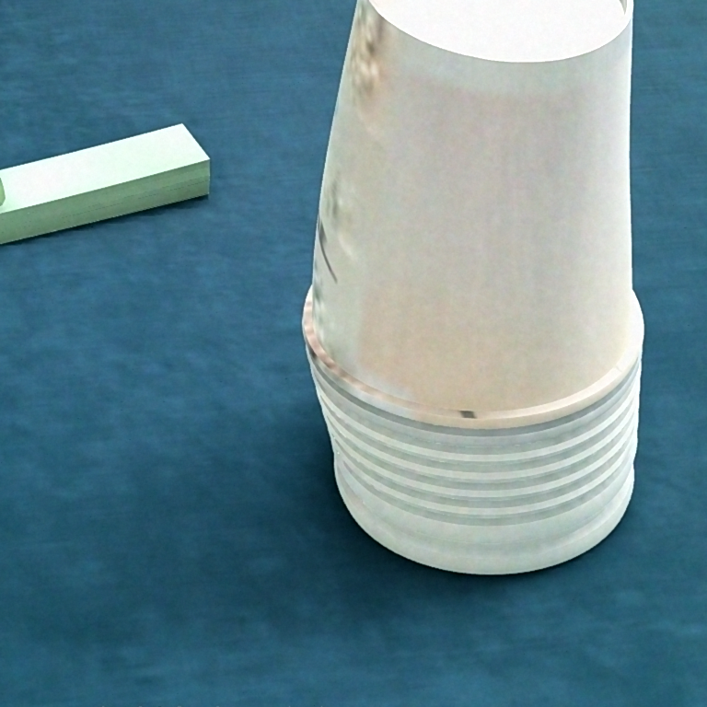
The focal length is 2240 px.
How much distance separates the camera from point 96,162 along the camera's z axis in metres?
0.59

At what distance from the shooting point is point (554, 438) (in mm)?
462

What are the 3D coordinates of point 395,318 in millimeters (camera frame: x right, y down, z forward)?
(8, -7, 450)

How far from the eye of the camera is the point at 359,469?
0.47 metres

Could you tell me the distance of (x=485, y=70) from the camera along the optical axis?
16.29 inches

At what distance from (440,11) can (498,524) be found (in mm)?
109

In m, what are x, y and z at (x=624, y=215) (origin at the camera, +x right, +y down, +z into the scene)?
(0.055, -0.028, 0.455)

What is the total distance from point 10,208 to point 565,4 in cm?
18.7

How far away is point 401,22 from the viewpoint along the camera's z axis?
43.0 cm

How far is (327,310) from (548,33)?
7.7 cm

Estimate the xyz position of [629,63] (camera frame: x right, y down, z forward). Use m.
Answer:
(0.054, -0.056, 0.434)

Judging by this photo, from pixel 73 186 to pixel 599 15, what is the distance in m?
0.19

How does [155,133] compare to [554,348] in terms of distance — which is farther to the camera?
[155,133]

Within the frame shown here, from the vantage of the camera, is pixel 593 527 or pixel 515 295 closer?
pixel 515 295

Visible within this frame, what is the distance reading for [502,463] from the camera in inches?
18.09

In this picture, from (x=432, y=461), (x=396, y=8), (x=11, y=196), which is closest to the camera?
(x=396, y=8)

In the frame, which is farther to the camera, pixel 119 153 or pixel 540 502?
pixel 119 153

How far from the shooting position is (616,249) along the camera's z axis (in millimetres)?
454

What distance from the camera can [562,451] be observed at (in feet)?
1.52

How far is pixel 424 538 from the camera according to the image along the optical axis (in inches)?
18.76

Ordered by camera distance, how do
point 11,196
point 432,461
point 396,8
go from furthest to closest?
point 11,196 > point 432,461 > point 396,8

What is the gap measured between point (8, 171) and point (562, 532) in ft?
0.63
